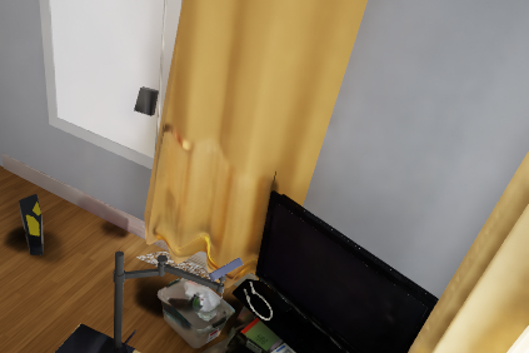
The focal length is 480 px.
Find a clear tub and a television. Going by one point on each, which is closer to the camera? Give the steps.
Clear tub: pixel (176, 289), depth ≈ 335.8 cm
Television: pixel (327, 276), depth ≈ 245.7 cm
Depths: 245.7 < 335.8
Closer: television
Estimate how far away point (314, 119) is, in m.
2.471
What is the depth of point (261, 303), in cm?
284.0
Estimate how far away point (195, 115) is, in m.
2.756
